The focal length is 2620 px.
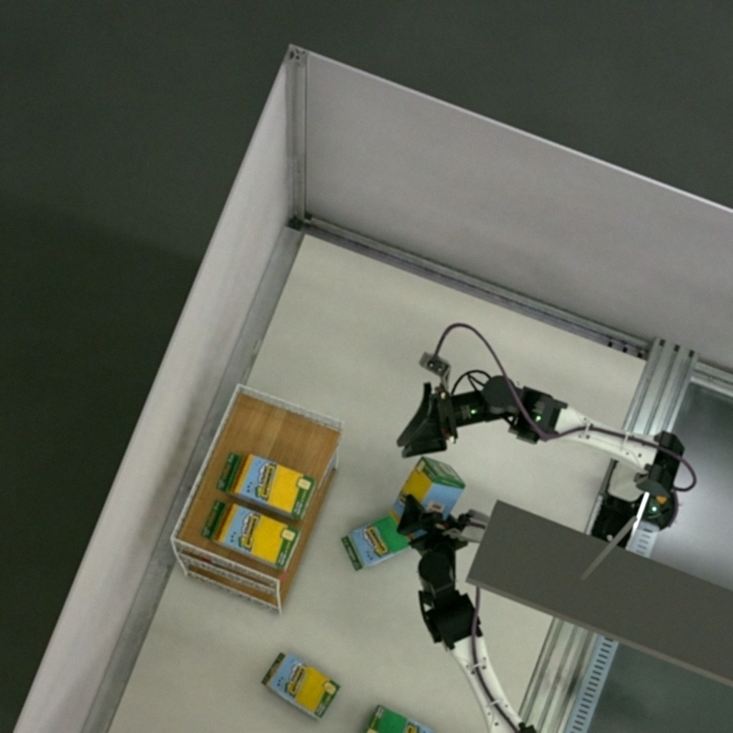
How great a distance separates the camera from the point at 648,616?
9.520 ft

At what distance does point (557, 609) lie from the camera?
290.1 cm

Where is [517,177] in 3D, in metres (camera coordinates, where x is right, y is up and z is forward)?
(0.251, 0.314, 4.357)

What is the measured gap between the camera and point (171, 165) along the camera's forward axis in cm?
583.6

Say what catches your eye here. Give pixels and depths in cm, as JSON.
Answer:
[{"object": "wire shelf", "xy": [253, 419], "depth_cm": 453.6}]

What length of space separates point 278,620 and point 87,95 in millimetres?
1531

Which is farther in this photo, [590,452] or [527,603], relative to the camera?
[590,452]

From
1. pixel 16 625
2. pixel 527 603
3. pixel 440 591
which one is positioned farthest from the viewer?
pixel 16 625

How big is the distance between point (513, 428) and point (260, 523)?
460mm

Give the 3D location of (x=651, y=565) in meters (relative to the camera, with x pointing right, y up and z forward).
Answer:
(0.318, -0.222, 2.913)

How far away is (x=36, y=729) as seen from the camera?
13.579 feet

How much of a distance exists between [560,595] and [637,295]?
76.18 inches

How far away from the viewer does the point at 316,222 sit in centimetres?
507.0

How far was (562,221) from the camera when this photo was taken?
4503 mm

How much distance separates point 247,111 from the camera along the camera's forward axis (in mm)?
5865

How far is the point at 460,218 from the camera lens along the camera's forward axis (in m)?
4.73

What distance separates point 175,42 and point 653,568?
10.557ft

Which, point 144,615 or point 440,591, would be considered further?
point 144,615
